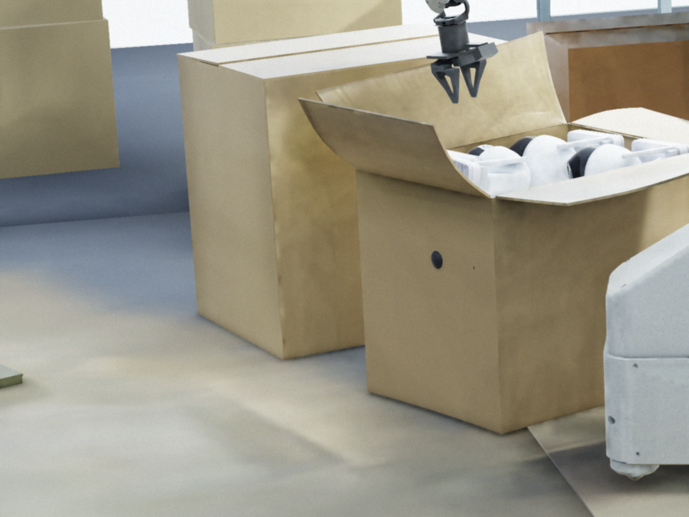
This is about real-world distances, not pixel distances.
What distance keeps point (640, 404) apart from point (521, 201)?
471 millimetres

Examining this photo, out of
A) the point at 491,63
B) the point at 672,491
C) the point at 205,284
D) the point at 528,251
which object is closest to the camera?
the point at 672,491

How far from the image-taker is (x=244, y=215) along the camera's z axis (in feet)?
16.260

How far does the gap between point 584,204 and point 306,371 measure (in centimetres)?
78.9

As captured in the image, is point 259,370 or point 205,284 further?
point 205,284

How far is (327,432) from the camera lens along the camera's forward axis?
14.365 feet

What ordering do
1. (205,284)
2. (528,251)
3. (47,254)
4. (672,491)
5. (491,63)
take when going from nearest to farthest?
(672,491), (528,251), (491,63), (205,284), (47,254)

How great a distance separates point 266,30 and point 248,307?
4.950 ft

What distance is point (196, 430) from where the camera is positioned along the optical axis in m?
4.437

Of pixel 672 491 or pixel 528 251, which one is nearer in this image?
pixel 672 491

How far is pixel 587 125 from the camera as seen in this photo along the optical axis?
15.662 ft

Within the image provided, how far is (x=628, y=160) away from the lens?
14.551 ft

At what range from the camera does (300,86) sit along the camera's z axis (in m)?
4.779

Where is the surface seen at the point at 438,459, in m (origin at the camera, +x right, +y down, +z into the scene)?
(0.173, 0.369, 4.182)

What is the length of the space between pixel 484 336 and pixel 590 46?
1.873 meters

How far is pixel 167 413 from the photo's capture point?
4551 mm

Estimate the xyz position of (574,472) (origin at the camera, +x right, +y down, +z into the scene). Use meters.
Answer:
(0.410, 0.381, 4.059)

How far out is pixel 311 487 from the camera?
4.068 m

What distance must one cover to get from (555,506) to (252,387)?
3.213 ft

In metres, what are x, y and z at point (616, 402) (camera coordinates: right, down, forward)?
(0.465, 0.245, 3.897)

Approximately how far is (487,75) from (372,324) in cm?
60.1

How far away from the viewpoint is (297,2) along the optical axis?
6335mm

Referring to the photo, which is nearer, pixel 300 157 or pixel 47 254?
pixel 300 157
